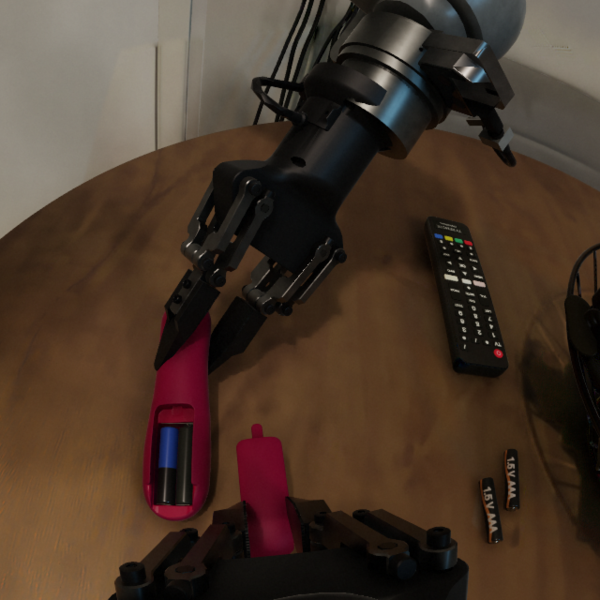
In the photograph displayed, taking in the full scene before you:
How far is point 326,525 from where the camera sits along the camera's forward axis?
5.67 inches

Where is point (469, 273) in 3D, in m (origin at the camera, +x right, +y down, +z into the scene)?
(0.149, -0.025, 0.412)

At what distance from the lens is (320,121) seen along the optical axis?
9.84 inches

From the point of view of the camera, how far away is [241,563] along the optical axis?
0.122 metres

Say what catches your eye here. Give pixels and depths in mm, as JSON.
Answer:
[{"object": "lettered battery", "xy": [489, 494], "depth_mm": 283}, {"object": "black wire basket", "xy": [575, 361], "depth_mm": 255}, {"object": "black remote control", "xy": [463, 266], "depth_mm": 415}]

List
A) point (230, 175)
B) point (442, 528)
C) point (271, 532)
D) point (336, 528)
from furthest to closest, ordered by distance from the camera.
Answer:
point (230, 175)
point (271, 532)
point (336, 528)
point (442, 528)

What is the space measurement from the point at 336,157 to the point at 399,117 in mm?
42

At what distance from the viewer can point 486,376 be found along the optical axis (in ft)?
1.165

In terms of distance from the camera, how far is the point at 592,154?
0.687 m

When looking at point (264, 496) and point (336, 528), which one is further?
point (264, 496)

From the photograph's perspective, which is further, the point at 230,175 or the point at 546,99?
the point at 546,99

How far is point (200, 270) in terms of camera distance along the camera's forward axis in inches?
10.20

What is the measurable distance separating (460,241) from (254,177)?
26.2cm

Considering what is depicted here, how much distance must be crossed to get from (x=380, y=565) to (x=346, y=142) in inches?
8.20

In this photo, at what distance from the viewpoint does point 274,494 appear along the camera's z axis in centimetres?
21.5

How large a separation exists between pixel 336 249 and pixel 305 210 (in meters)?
0.033

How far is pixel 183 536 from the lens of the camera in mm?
131

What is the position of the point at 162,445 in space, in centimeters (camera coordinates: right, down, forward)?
(-7.5, 8.0, 25.2)
